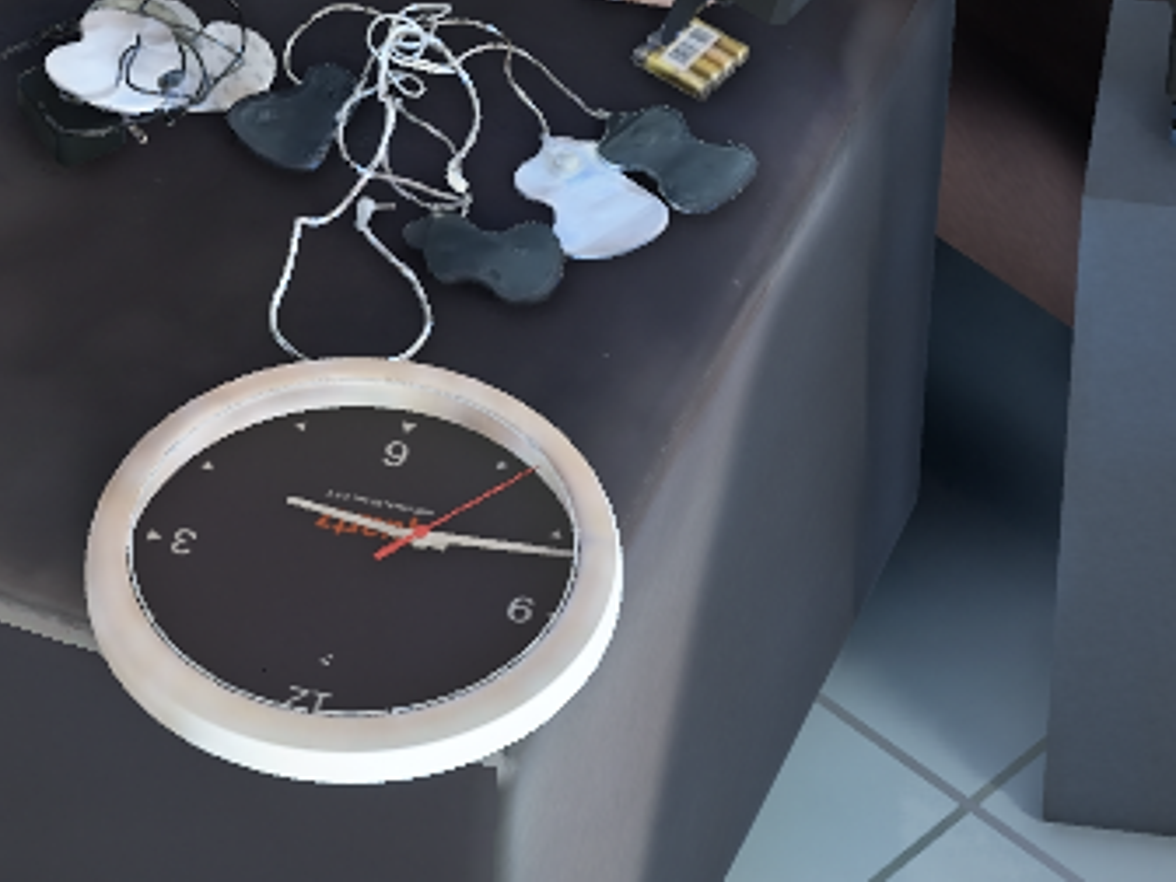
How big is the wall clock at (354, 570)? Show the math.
Real size ≈ 24.8 cm
Endpoints: (84, 570), (622, 570)
Size in pixels = 622 - 84 = 538 px
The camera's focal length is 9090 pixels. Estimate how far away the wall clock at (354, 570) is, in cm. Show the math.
Distance = focal length · real size / size in pixels = 9090 · 24.8 / 538 = 419.0 cm
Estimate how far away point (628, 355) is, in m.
4.327
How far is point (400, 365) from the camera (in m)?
4.267
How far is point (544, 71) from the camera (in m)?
4.457
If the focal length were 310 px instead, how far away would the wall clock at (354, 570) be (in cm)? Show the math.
Distance = focal length · real size / size in pixels = 310 · 24.8 / 538 = 14.3 cm
